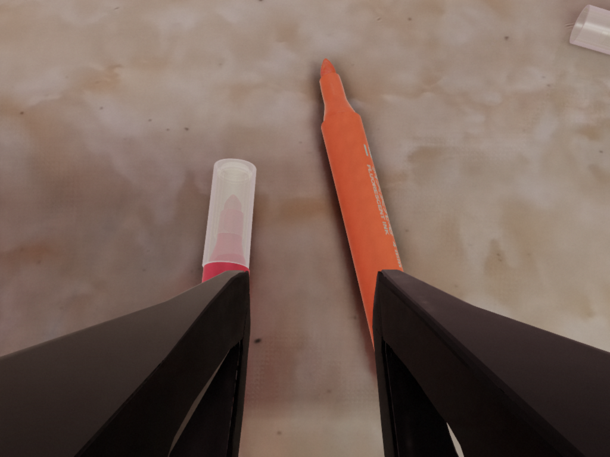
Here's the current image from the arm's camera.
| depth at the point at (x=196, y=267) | 18.1 centimeters |
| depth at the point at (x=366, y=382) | 16.8 centimeters |
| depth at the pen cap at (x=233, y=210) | 17.2 centimeters |
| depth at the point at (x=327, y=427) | 16.3 centimeters |
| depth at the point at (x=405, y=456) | 8.0 centimeters |
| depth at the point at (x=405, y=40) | 21.7 centimeters |
